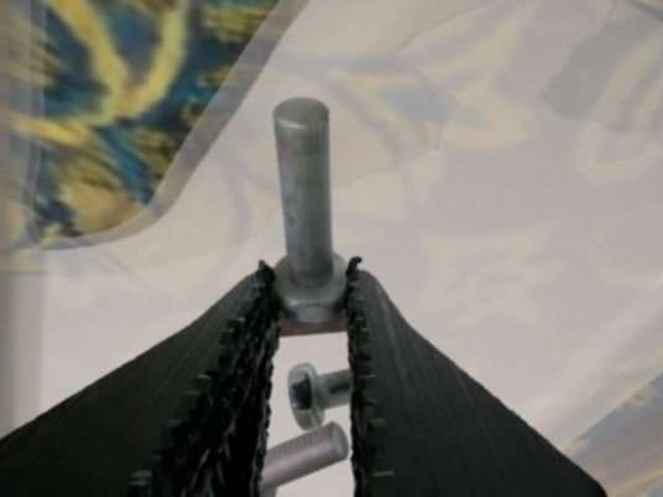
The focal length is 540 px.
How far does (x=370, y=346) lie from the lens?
3.00 inches

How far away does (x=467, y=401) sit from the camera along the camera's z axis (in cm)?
6.2

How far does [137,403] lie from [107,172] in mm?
69

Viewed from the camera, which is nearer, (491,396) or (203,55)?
(491,396)

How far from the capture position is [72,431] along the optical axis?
58mm

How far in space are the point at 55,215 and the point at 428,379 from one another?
98mm

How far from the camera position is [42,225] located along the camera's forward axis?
0.129 m

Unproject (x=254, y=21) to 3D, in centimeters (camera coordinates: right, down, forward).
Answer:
(-1.4, -4.1, 9.8)

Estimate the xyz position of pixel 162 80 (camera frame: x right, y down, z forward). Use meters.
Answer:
(-0.032, -0.032, 0.104)

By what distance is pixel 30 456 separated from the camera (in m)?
0.054

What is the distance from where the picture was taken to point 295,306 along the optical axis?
110 millimetres

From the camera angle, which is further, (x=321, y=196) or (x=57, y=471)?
(x=321, y=196)

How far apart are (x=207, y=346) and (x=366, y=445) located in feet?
0.099

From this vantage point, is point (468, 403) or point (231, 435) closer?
point (468, 403)

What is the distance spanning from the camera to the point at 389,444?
0.179ft

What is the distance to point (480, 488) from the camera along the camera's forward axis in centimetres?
4.8
